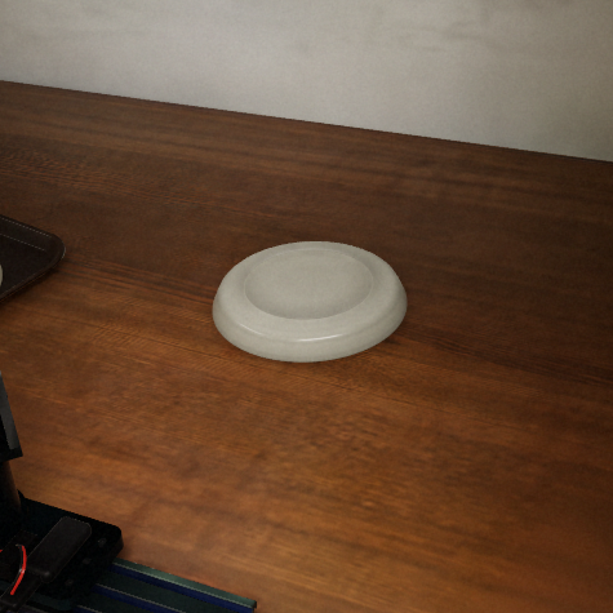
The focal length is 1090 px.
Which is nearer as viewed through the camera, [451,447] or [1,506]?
[1,506]

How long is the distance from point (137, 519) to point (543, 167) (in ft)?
2.195

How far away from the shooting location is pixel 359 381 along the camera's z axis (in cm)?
92.7

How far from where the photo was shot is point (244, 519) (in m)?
0.797

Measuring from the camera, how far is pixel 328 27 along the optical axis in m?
1.299

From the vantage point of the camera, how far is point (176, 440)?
87.5 centimetres

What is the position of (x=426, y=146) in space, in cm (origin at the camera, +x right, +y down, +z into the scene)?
(14.4, -19.2, 130.1)

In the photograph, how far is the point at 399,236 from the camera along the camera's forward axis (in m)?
1.127

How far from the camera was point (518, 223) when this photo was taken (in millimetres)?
1136

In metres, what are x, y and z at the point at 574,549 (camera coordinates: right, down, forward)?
(0.187, 0.169, 0.756)

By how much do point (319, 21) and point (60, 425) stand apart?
2.078ft

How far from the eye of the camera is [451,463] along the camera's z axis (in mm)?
835

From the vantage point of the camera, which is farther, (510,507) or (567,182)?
(567,182)

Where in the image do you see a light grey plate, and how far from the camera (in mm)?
(261, 307), 989 mm

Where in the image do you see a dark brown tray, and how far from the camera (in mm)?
(31,244), 1144 mm

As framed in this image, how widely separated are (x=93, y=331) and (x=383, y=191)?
37.9 cm

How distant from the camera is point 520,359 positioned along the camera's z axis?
941mm

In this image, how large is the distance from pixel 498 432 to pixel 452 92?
54.5 centimetres

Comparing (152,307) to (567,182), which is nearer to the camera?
(152,307)
